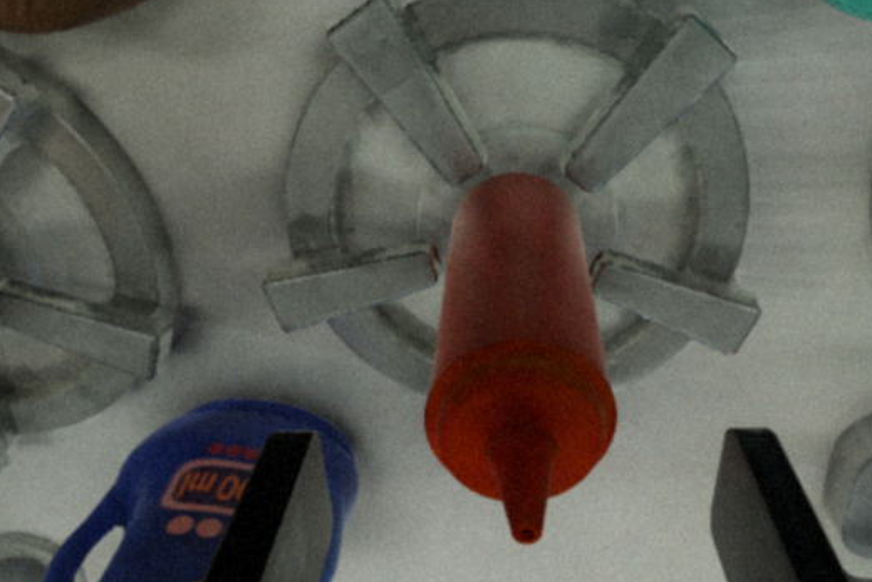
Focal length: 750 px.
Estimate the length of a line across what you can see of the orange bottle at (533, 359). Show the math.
Real span ≈ 3.3 cm
Edges: (436, 345), (606, 370)
Span in the image = sqrt((606 - 436)^2 + (370 - 345)^2) = 172 px
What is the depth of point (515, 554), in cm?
29.4
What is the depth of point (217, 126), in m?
0.208
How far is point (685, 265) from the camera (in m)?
0.223
